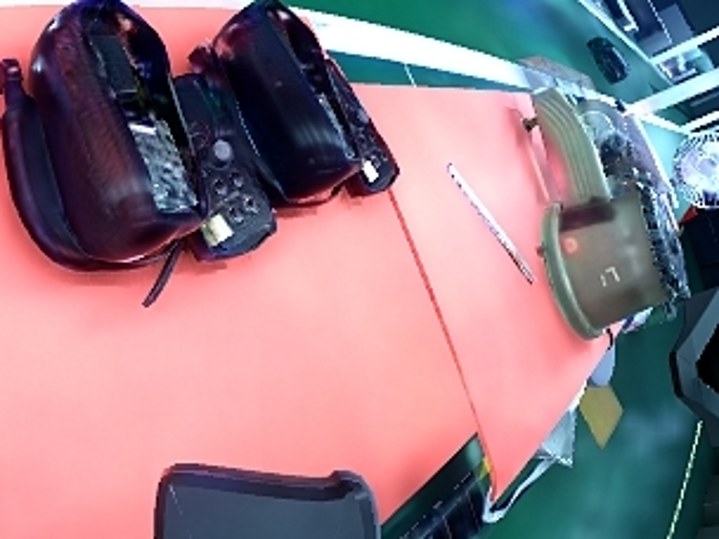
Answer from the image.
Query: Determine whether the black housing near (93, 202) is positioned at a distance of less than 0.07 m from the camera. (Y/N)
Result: N
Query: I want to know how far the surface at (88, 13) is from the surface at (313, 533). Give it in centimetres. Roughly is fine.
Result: Roughly 21 cm.
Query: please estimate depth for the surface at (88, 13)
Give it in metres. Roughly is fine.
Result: 0.19 m from the camera.
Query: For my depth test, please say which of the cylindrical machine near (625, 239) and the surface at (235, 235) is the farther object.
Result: It's the cylindrical machine near (625, 239).
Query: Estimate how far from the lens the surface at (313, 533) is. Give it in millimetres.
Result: I'd estimate 84 mm.
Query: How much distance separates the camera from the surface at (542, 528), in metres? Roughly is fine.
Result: I'd estimate 1.72 m.
